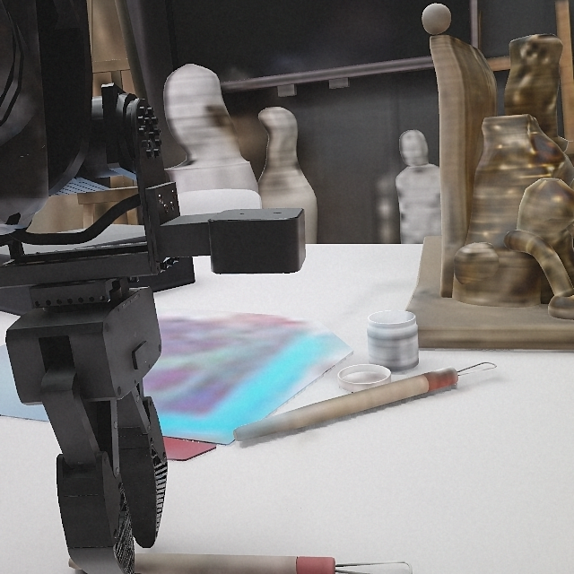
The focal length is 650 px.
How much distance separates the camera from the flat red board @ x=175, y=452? 556 millimeters
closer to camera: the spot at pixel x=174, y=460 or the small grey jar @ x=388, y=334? The spot at pixel x=174, y=460
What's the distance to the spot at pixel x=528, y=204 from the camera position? 788 millimeters
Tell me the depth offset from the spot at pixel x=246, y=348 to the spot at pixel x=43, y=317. -467 millimeters
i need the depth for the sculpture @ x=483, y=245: 818 millimeters
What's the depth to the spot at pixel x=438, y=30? 809 millimeters
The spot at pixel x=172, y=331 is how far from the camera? 910 millimeters
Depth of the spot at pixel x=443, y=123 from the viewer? 823 millimeters
